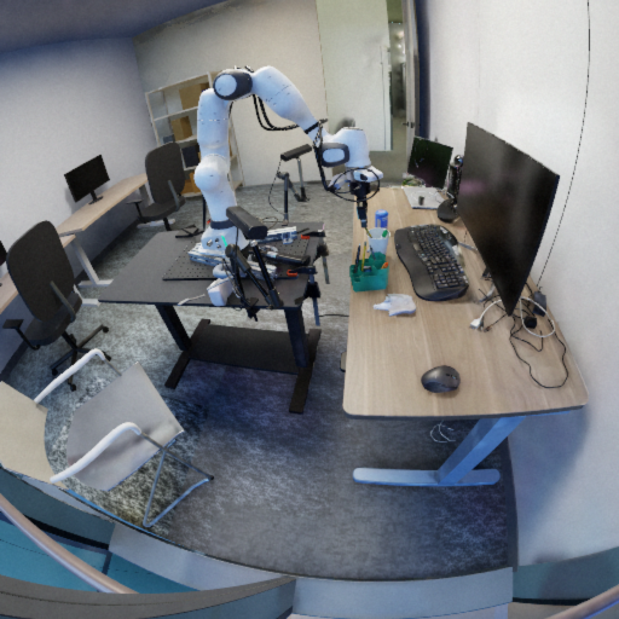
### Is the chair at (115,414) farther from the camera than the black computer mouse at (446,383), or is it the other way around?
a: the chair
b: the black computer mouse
a

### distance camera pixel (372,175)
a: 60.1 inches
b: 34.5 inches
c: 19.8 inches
b

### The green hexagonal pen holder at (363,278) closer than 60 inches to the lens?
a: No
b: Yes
b

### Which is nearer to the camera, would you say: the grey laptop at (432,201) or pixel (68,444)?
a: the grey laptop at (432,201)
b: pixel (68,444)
b

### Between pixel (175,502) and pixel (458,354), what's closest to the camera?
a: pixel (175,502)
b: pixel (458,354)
b

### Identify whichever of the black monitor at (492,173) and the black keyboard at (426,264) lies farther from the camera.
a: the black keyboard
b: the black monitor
a

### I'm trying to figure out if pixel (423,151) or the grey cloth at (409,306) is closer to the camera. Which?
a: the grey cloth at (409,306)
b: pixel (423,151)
a

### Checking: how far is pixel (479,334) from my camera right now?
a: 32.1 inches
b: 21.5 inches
a

